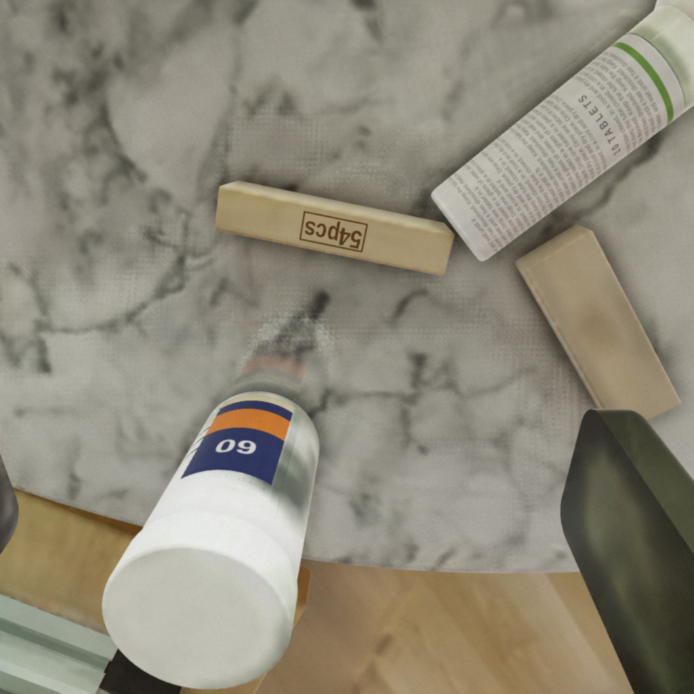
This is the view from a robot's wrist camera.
(1) What is the range offset of the point at 47,565 behind the point at 286,499? Use m. Just the number.
Solution: 0.125
(2) How far away from the viewer does the wooden block seen at 584,327 sit? Use m. Just the number.
Solution: 0.192
(3) How far back from the lens is the white tube seen at 497,192? Use m. Just the number.
Solution: 0.165
